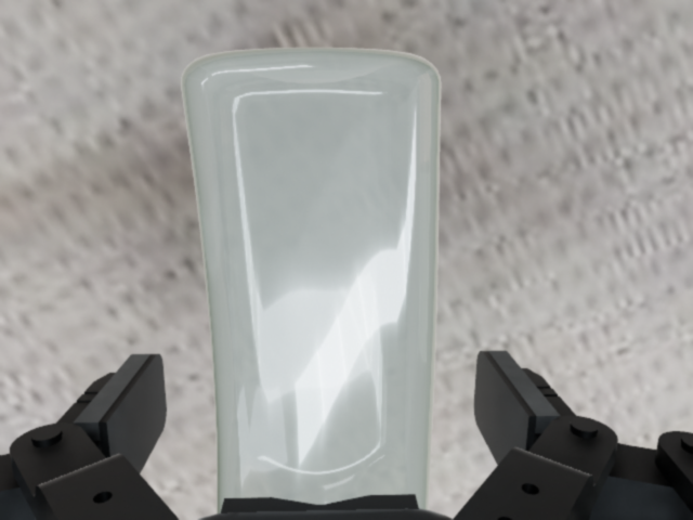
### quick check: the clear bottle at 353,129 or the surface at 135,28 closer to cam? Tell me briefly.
The clear bottle at 353,129 is nearer.

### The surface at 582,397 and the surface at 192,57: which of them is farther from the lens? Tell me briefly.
the surface at 582,397

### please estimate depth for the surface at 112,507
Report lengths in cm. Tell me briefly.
It's about 7.4cm away.

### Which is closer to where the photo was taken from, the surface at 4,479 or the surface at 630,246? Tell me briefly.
The surface at 4,479, it seems.

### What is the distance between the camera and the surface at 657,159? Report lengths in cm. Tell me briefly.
17.4cm or so.

